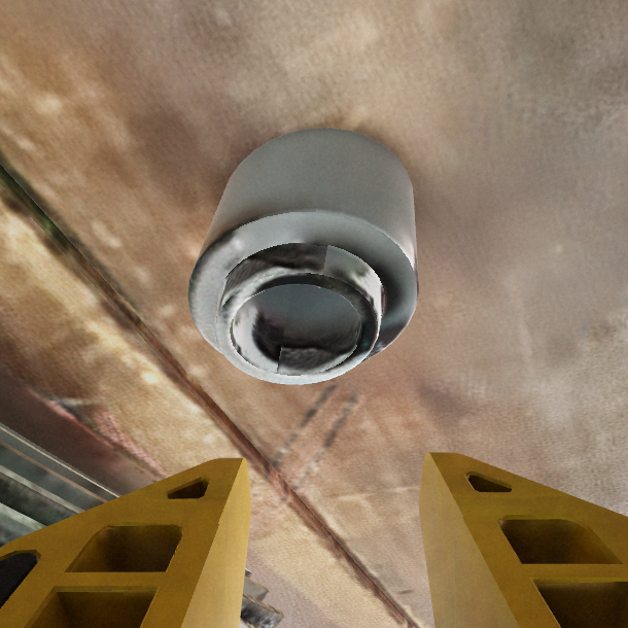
proximity winner the point at (333, 294) vs the point at (576, 595): the point at (576, 595)
proximity winner the point at (599, 559) vs the point at (210, 264): the point at (599, 559)
proximity winner the point at (393, 339) vs the point at (294, 211): the point at (294, 211)
